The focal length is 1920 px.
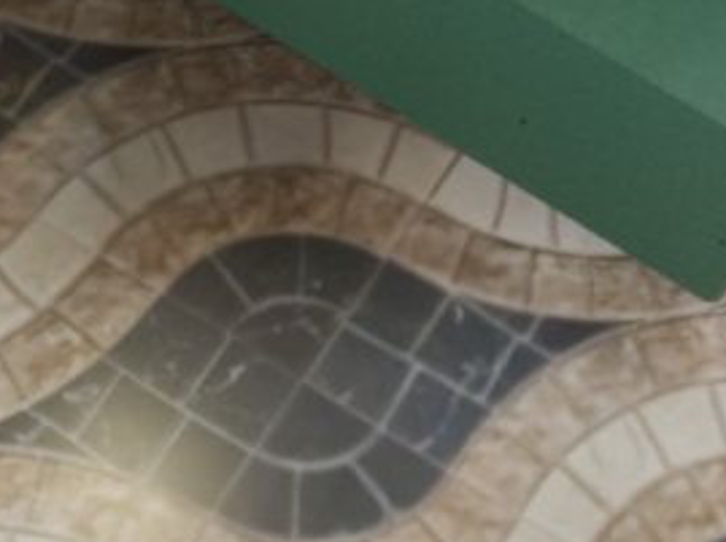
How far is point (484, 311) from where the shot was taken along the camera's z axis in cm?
138.6

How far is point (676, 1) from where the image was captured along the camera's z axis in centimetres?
121.8

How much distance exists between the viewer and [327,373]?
1.345m

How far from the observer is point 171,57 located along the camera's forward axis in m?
1.440

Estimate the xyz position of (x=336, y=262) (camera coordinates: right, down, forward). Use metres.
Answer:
(-0.019, -0.006, 1.385)

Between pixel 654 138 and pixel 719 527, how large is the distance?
0.954 feet

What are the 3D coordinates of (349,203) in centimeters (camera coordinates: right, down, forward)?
(-1.0, -5.0, 140.8)

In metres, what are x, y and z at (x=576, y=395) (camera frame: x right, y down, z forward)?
(0.151, 0.088, 1.367)

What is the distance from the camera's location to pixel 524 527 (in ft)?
4.323

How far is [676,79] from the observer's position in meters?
1.191

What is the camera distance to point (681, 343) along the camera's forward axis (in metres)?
1.398

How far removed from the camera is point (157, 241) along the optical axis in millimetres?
1370

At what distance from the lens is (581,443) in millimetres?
1352

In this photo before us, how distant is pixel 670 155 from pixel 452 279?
22.3 centimetres

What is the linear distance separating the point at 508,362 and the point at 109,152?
328 millimetres
